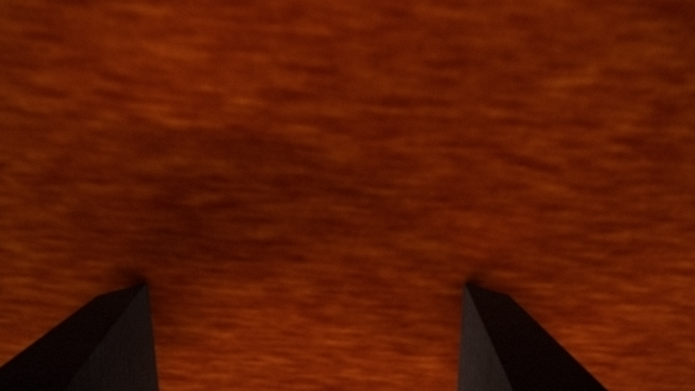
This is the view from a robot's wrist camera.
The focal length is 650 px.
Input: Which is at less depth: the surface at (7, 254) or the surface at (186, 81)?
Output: surface at (186, 81)
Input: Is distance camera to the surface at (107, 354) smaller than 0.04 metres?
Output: no
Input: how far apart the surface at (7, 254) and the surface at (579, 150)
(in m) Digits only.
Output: 0.097
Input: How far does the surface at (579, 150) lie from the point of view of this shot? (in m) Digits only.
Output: 0.099
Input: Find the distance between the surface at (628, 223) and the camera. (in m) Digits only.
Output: 0.108
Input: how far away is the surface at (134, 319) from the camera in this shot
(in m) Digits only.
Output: 0.108
